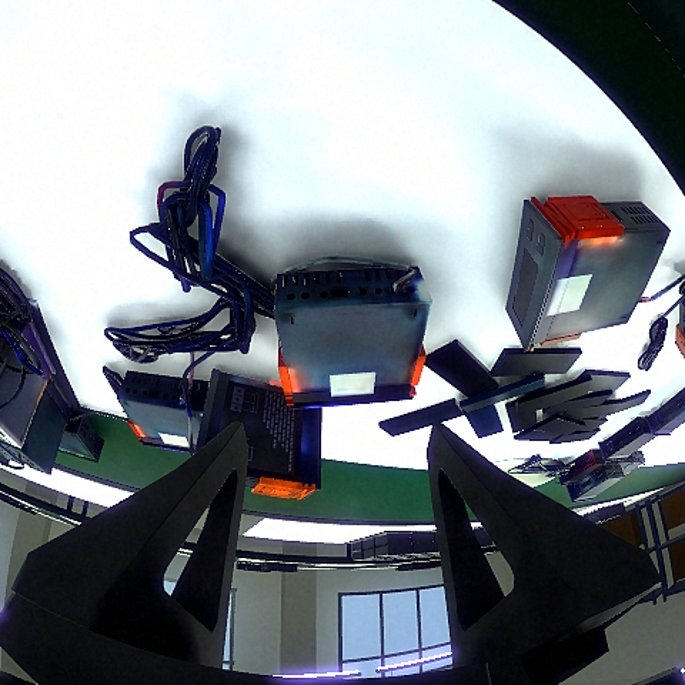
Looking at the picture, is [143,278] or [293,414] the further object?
[293,414]

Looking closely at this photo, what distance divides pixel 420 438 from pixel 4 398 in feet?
1.219

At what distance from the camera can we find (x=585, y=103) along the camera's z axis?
0.099 m

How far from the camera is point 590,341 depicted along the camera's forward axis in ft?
0.746

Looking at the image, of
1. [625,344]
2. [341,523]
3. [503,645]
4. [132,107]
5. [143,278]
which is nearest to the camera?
[503,645]

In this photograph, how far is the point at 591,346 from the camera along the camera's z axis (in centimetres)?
23.2

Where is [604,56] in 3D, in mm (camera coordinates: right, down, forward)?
(110, -118, 81)

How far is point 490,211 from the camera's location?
0.148 m

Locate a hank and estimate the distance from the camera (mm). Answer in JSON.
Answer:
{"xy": [209, 153], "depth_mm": 102}

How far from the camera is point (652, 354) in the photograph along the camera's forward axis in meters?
0.223

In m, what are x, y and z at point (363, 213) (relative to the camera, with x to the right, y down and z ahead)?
(0.009, -0.058, 0.150)

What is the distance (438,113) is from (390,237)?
6.4 cm

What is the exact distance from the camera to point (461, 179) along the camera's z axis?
0.445 feet

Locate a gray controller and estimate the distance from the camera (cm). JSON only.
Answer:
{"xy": [318, 347], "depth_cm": 17.3}

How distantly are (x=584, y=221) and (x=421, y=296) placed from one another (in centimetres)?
8.4

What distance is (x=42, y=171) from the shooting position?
114 millimetres

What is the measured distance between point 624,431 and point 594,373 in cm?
24.1

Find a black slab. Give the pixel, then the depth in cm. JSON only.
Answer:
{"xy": [444, 364], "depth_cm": 23.4}

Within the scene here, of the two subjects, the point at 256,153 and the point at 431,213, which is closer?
the point at 256,153

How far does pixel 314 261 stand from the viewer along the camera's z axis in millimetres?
166
